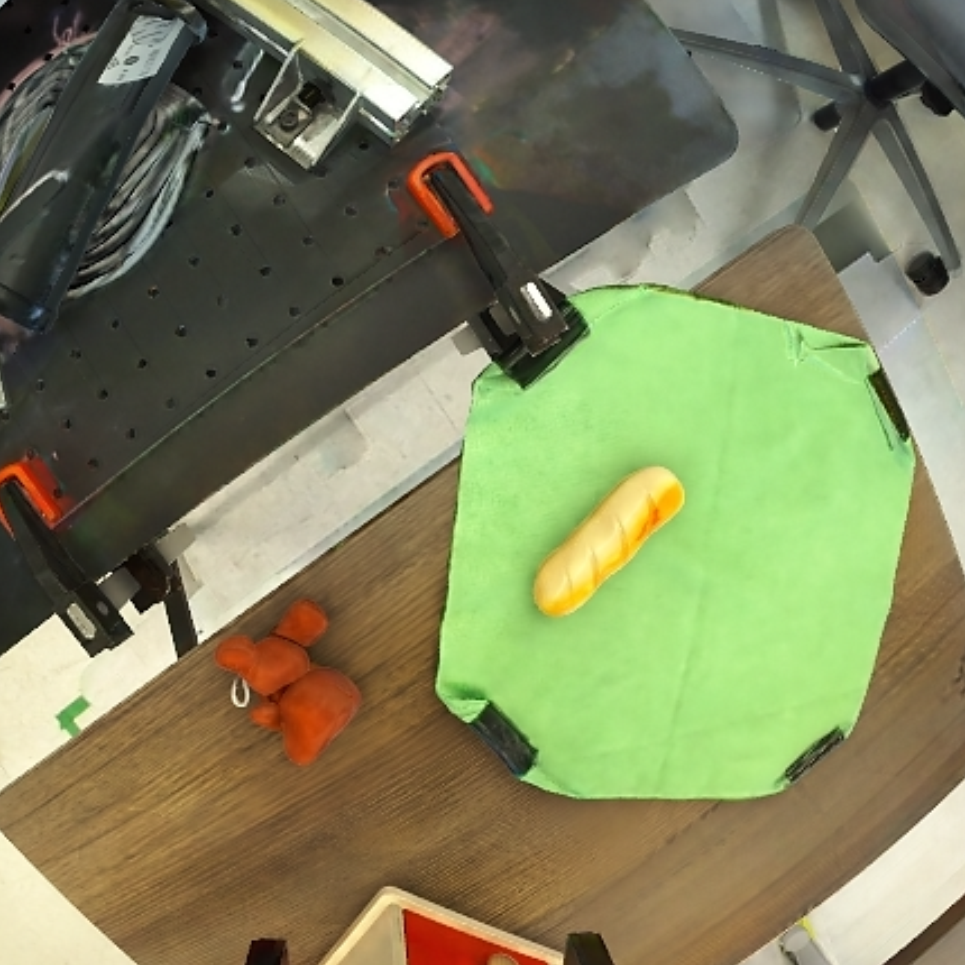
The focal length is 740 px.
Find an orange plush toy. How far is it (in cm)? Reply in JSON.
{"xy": [286, 672], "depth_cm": 36.2}
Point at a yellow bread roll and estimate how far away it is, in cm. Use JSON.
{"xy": [602, 553], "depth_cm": 36.3}
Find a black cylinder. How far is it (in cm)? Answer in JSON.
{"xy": [48, 198], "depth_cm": 28.2}
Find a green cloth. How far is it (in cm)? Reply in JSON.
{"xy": [809, 429], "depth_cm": 38.2}
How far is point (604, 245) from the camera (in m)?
1.047
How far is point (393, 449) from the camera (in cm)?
108.9
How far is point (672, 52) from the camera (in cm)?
33.6
